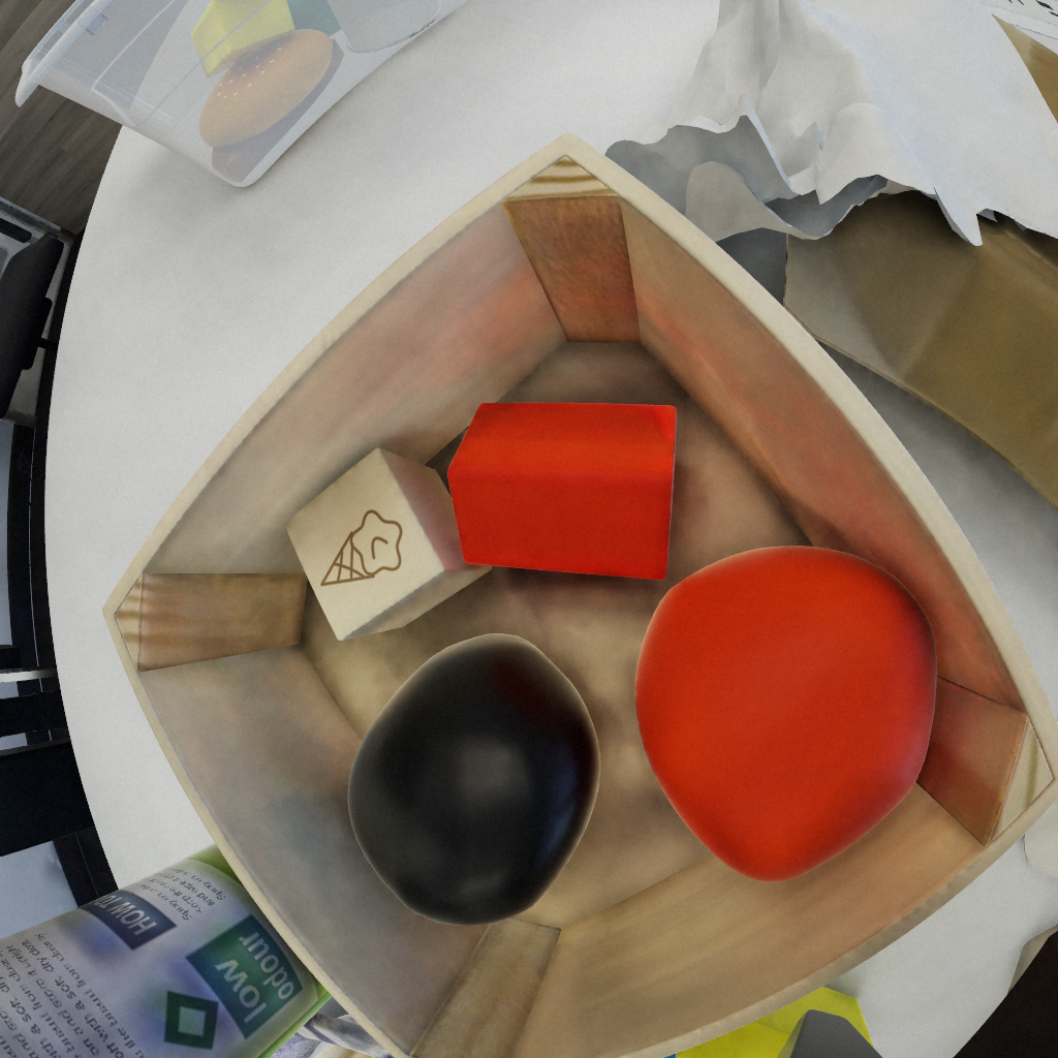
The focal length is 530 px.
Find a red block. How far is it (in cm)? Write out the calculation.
Location: (578, 481)
Edges: (448, 479), (672, 493)
Size in the image = √((672 − 448)² + (493 − 479)²) = 224 px
True size ≈ 4.0 cm
Distance = focal length × true size / size in the image = 530 × 4.0 / 224 = 9.5 cm
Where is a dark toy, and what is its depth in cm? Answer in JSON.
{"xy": [493, 815], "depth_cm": 7.3}
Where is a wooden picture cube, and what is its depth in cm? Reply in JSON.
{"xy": [391, 527], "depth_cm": 10.2}
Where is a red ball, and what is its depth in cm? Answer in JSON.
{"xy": [739, 682], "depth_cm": 6.7}
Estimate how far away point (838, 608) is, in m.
0.065
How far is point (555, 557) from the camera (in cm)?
9.9
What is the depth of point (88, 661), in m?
0.176
